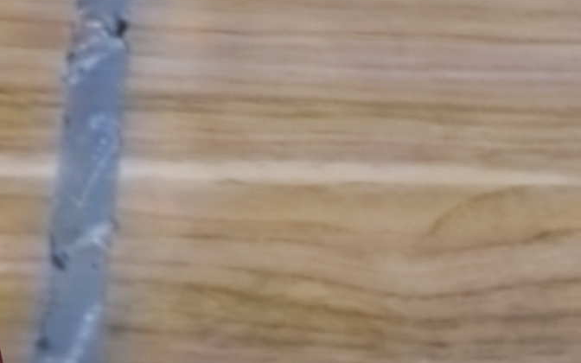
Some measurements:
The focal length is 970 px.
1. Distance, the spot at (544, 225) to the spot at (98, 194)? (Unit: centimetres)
I get 13.9cm.
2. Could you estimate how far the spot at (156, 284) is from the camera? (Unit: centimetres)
That's 29.4cm.
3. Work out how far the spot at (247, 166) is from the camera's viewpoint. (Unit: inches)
About 12.1in from the camera.
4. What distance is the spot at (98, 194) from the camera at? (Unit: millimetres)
305mm, roughly.
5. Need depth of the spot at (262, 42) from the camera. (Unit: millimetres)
325mm, roughly.
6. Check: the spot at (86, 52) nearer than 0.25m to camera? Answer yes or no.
no
